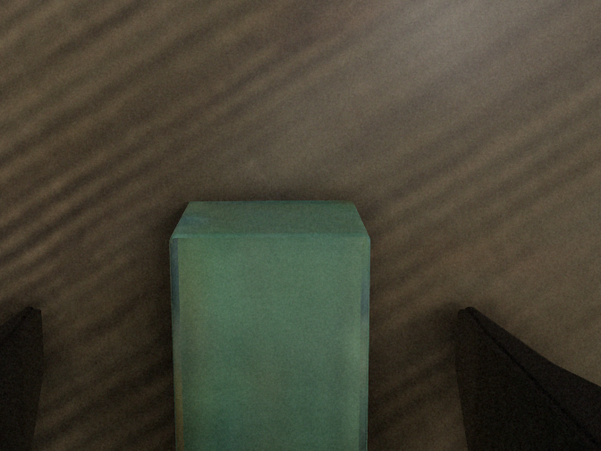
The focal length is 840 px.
<question>Estimate the true distance between the point at (351,351) and the point at (228,10).</question>
<answer>6.2 centimeters</answer>
<question>What's the range from the camera to the point at (399,40)?</question>
<answer>14.6 centimeters</answer>
<question>what depth is the point at (430,404) at</question>
<answer>15.9 centimeters</answer>
